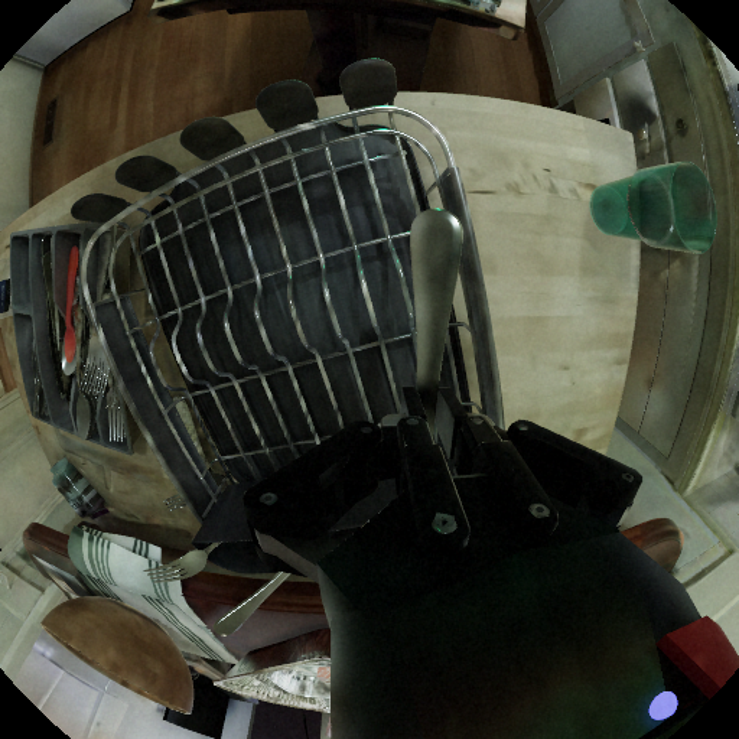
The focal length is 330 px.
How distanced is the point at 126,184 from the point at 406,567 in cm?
29.1

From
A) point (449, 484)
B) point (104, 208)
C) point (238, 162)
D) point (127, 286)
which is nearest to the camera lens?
point (449, 484)

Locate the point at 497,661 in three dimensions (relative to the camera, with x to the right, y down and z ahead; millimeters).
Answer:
(15, 35, 26)

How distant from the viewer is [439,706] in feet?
0.076

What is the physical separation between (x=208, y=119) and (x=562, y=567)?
0.858 ft

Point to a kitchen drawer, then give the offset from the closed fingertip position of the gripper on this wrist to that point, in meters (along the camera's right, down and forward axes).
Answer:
(673, 160), offset (0.694, -0.515, 0.249)

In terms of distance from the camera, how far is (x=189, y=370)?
339mm

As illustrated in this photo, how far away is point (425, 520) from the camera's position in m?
0.070

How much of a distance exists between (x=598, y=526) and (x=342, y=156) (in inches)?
13.00

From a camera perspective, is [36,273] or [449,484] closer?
[449,484]

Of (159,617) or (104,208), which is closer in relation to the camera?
(104,208)

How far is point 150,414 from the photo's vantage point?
274 millimetres

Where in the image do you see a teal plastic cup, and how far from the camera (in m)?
(676,217), 0.213 m

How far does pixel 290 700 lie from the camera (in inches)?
13.75

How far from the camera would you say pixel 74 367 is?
0.329m

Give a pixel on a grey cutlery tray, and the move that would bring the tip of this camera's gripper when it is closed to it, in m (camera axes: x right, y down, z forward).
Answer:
(20, 246), offset (-0.553, -0.203, 0.092)

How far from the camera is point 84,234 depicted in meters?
0.256

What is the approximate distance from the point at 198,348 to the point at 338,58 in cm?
65.6

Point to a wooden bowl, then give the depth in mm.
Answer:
[149, 647], 262 mm

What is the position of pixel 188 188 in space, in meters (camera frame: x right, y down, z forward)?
(-0.191, -0.191, 0.272)

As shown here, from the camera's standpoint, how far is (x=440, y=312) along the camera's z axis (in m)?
0.149
